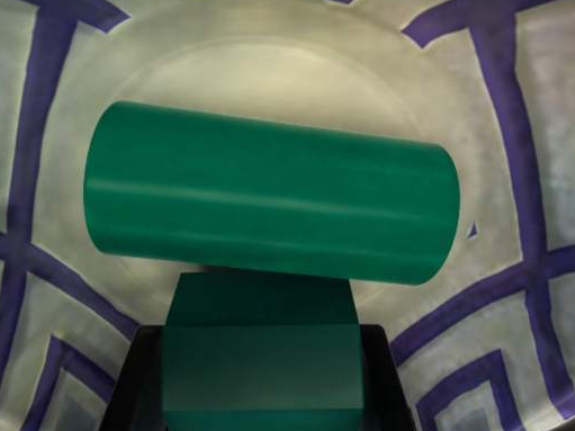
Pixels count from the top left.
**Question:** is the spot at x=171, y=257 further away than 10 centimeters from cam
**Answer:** No.

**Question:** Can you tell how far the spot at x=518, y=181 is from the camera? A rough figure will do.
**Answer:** 7 centimeters.

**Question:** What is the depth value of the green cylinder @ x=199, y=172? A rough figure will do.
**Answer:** 5 centimeters.

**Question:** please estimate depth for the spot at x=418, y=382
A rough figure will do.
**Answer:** 10 centimeters.

